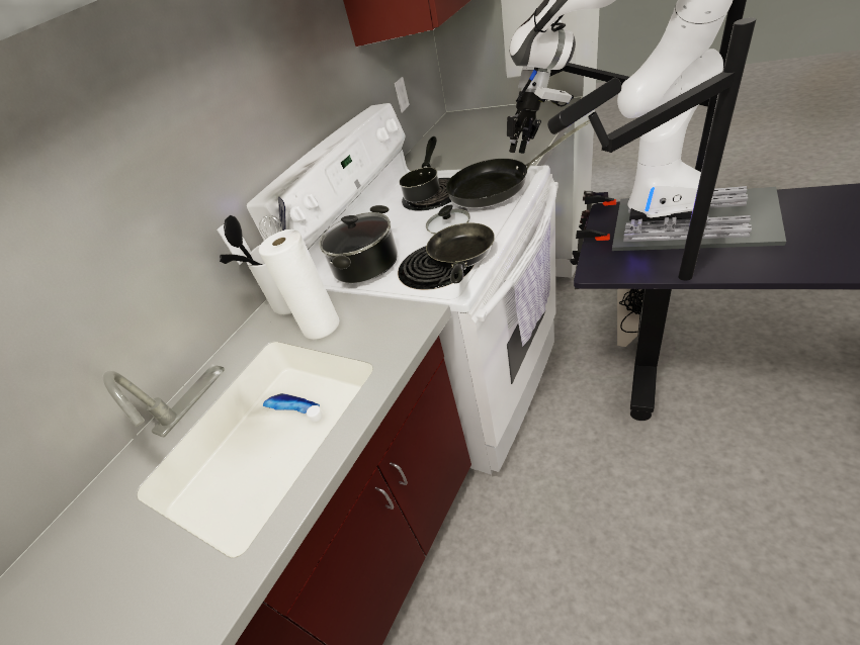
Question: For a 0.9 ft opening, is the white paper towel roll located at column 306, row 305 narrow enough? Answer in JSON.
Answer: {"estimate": true}

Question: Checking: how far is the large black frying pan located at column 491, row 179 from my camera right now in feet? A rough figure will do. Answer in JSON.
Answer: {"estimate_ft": 5}

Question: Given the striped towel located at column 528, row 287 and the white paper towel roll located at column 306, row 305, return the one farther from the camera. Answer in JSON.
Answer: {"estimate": "striped towel"}

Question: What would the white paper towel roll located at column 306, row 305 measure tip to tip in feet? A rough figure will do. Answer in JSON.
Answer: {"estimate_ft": 1}

